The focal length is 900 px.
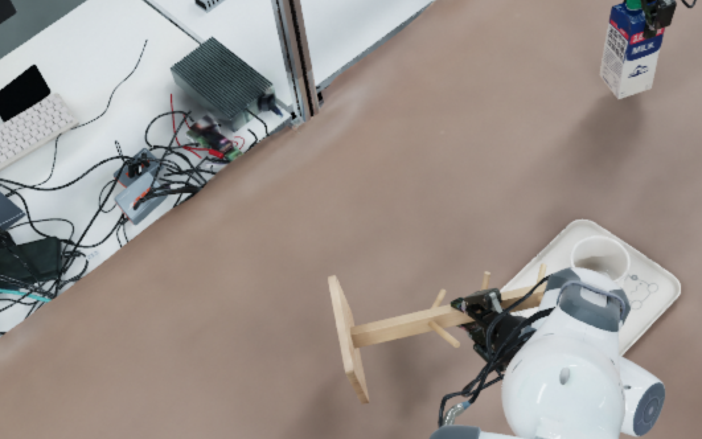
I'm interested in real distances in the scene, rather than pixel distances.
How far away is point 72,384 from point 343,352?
58.7 centimetres

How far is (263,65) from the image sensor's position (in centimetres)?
203.5

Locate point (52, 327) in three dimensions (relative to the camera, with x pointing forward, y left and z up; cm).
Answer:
(169.4, 57.1, -20.6)

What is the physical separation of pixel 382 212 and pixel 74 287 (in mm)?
620

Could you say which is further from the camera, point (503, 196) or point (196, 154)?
point (196, 154)

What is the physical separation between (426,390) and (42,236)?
0.851 meters

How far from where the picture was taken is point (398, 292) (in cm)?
166.0

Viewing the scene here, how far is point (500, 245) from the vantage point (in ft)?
5.556

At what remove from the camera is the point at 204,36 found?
2.110m

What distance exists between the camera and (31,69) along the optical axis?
2.105m

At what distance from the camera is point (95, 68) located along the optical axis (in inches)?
82.40

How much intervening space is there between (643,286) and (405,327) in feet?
1.560

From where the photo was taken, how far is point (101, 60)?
2106 millimetres

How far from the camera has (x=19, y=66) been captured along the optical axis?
2.126 metres

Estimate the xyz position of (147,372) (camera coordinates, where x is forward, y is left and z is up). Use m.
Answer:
(1.622, 0.369, -0.276)

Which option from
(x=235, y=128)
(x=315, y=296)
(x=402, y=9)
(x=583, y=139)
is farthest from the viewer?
(x=402, y=9)

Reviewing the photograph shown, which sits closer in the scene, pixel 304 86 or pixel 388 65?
pixel 304 86
